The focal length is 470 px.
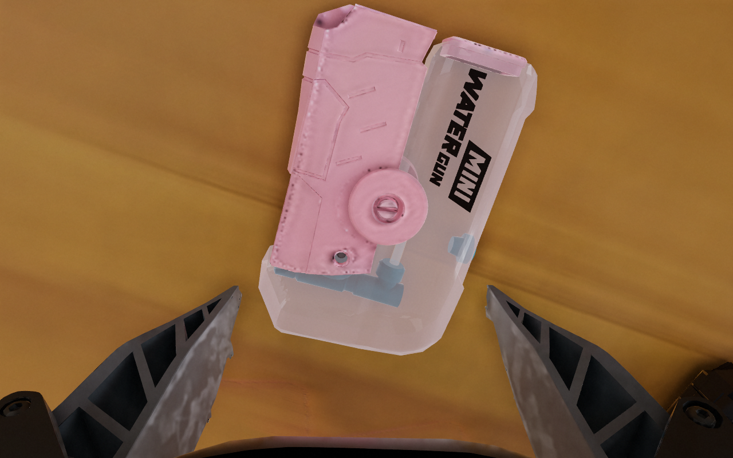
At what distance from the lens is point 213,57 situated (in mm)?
139

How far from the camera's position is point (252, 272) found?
0.531ft

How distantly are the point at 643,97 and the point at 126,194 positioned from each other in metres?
0.163

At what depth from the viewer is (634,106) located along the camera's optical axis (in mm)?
143

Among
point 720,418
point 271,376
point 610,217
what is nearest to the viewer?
point 720,418

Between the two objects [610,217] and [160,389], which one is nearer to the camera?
[160,389]

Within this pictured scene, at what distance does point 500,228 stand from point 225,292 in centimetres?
8.9

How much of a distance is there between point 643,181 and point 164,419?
15.0cm

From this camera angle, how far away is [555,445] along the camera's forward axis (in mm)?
97

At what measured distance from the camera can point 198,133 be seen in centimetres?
14.6

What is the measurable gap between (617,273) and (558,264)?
2.1cm

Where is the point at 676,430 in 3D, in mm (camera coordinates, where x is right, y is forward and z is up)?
(52, 79, -34)

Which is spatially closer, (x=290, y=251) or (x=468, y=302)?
(x=290, y=251)

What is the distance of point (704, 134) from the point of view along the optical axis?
5.72 inches

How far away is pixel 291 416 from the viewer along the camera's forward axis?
0.597 feet

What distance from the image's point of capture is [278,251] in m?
0.132

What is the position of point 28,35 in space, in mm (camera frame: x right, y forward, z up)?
(-98, 137, 56)

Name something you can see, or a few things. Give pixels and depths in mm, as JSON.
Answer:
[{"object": "pink water gun", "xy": [385, 132], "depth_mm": 120}]
